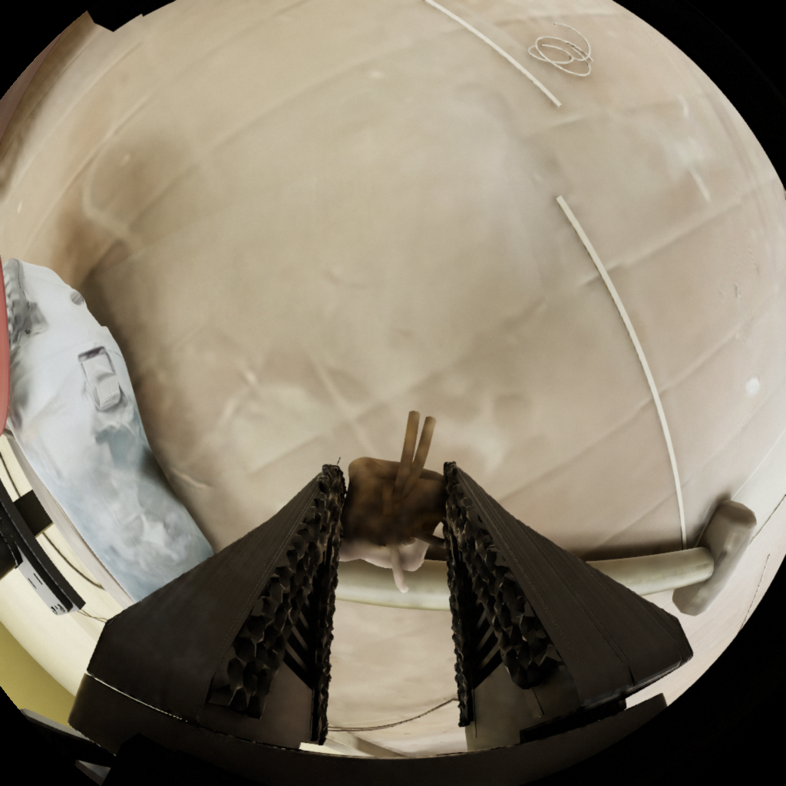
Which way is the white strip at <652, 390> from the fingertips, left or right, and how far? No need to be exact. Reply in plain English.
I need to move sideways to line up with the white strip at <652, 390>, and the move is 14cm to the right.
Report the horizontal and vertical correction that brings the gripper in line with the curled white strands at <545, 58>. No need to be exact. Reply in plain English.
The planar move that aligns the end effector with the curled white strands at <545, 58> is 8cm to the right and 17cm up.
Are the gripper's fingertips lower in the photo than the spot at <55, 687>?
No.
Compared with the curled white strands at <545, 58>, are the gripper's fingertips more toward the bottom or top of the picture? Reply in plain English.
The gripper's fingertips are nearer the bottom of the picture than the curled white strands at <545, 58>.
